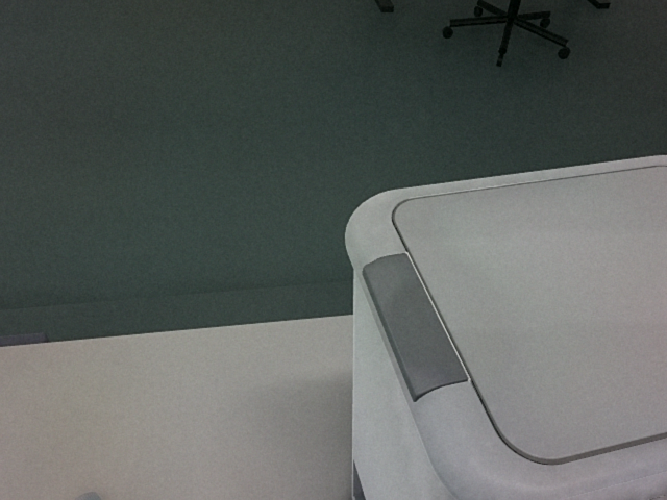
* **point (470, 460) camera range:** 0.214 meters
* **more remote of point (405, 208) and point (564, 379):** point (405, 208)
* **point (463, 329) depth from viewpoint:** 0.255 meters
* **point (147, 313) depth from viewpoint:** 1.650 meters
* **straight-line distance point (470, 460) to point (98, 471):** 0.458 meters
* **lens-to-point (98, 471) distance:** 0.556 meters
